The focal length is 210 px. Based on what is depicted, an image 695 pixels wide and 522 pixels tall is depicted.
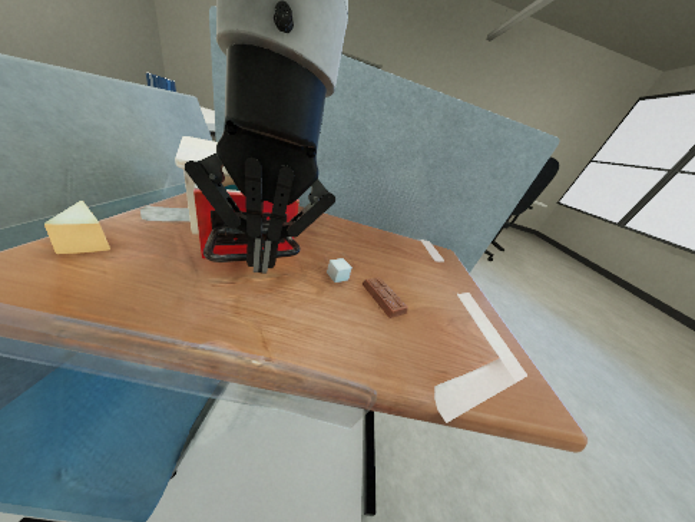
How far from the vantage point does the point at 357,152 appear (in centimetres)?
45.2

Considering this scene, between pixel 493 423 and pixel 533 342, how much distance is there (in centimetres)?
171.0

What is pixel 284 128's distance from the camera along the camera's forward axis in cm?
15.8

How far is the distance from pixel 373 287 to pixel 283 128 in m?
0.207

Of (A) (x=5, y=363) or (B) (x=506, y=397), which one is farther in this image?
(A) (x=5, y=363)

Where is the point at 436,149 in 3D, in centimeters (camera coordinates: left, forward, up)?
(-18.6, 43.4, 22.8)

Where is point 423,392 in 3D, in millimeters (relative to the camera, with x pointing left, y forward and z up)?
(-72, 195, -122)

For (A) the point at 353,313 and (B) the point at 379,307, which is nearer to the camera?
(A) the point at 353,313

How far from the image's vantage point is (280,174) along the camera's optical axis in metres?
0.184

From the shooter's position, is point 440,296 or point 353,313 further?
point 440,296

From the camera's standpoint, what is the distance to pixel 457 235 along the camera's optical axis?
52.3cm

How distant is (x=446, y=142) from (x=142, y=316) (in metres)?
0.531

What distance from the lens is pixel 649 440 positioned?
0.975 meters

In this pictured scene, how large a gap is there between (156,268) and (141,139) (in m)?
0.345

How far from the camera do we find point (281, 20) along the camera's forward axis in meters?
0.126

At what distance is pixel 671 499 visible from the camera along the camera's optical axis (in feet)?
2.560

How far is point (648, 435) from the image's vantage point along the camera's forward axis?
1.001 meters
